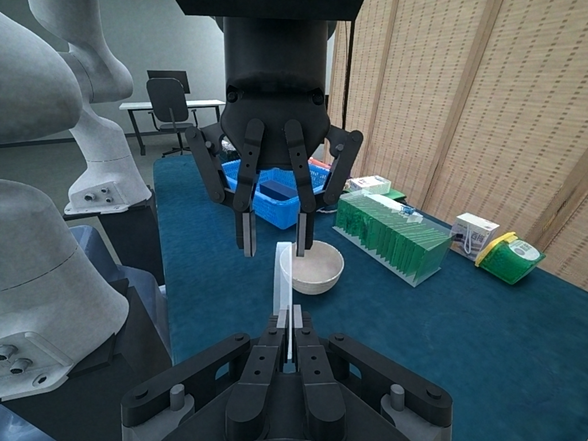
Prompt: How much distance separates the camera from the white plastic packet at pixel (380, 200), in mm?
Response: 545

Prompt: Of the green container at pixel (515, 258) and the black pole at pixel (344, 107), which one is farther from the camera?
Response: black pole

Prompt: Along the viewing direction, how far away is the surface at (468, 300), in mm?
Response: 422

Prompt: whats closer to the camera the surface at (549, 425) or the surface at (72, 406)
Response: surface at (549, 425)

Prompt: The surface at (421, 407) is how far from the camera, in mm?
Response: 86

